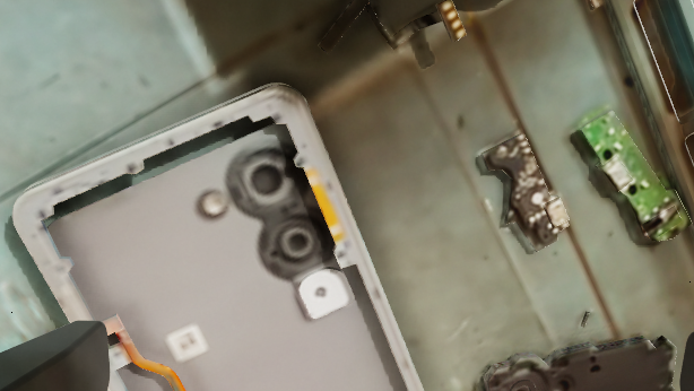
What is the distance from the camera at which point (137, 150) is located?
0.171m

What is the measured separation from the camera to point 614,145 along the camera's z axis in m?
0.204

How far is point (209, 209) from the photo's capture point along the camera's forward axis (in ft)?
0.605

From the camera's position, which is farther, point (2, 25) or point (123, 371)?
point (123, 371)

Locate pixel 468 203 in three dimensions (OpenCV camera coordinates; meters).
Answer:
(0.034, 0.002, 0.204)

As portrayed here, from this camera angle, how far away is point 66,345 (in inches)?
3.69

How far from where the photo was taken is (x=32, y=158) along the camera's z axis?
6.91 inches

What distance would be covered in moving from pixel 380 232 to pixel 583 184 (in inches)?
2.43

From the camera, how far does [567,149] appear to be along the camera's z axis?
0.206m

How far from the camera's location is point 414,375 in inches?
8.01

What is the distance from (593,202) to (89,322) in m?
0.155

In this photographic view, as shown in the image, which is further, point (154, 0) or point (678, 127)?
point (678, 127)

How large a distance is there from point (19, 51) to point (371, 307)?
110 millimetres

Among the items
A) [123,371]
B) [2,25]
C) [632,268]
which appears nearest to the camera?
[2,25]

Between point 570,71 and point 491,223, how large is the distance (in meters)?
0.047

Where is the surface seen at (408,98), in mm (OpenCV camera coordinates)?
(16, -26, 192)

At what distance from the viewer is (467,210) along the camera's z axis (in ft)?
0.670
